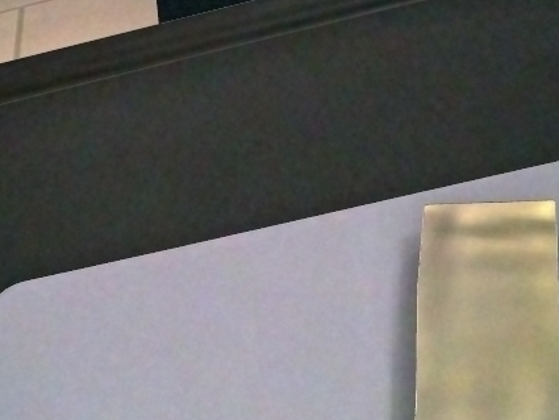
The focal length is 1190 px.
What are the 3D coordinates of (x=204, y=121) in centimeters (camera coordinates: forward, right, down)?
(33.2, -2.1, -2.5)

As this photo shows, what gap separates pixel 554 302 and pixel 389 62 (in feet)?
0.408

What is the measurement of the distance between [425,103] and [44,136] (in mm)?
110

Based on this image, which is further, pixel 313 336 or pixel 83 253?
pixel 83 253

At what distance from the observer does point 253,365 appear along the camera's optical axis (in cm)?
24.7

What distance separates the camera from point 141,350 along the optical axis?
0.256m

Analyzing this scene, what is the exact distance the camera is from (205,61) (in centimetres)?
35.7

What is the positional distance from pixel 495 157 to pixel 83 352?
0.111 meters

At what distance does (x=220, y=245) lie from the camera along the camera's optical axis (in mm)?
278

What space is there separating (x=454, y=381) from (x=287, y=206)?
89mm

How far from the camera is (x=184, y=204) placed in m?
0.305

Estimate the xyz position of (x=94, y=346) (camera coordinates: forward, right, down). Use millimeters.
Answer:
(259, -41, 30)

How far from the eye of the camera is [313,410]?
234 mm

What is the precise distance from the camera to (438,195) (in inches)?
10.91

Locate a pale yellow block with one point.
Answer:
(489, 315)

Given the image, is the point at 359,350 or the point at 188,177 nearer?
the point at 359,350

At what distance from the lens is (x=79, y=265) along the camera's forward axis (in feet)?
0.964

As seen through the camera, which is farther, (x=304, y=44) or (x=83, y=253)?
(x=304, y=44)
